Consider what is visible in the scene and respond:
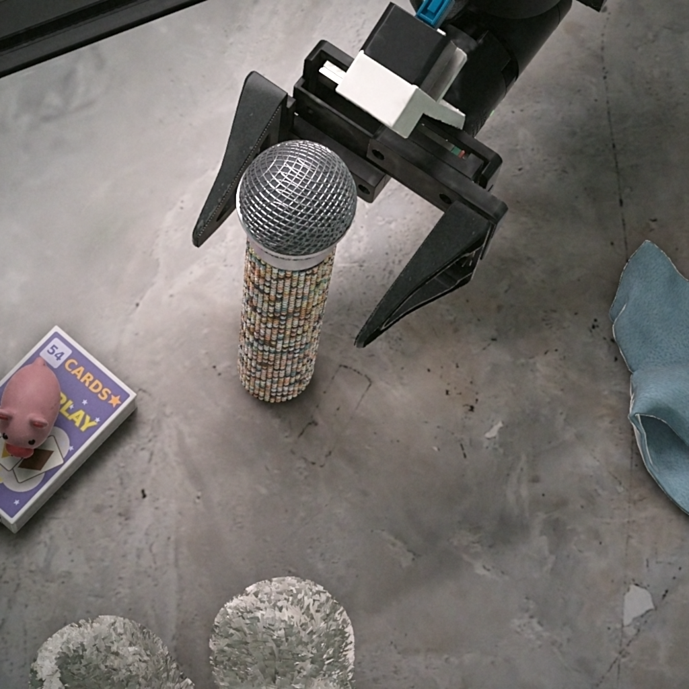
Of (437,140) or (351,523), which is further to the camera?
(351,523)

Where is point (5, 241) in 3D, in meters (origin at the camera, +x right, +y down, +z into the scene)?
(-0.175, -0.053, 1.009)

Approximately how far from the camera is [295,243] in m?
0.781

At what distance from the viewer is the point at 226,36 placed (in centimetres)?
105.8

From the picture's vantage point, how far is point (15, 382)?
93.6cm

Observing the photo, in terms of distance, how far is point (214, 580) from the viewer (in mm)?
958

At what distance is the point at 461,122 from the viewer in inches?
34.43

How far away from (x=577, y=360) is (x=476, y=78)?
184mm

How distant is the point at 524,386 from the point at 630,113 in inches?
6.67

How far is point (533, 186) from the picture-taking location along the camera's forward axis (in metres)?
1.042

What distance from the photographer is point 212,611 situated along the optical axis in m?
0.953

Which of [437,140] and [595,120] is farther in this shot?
[595,120]

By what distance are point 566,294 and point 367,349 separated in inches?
4.30

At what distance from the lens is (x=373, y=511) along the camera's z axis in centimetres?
97.6

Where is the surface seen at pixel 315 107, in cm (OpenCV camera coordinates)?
(-1.3, -10.9, 90.2)

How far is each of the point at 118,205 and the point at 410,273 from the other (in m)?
0.219

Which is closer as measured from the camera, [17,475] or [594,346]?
[17,475]
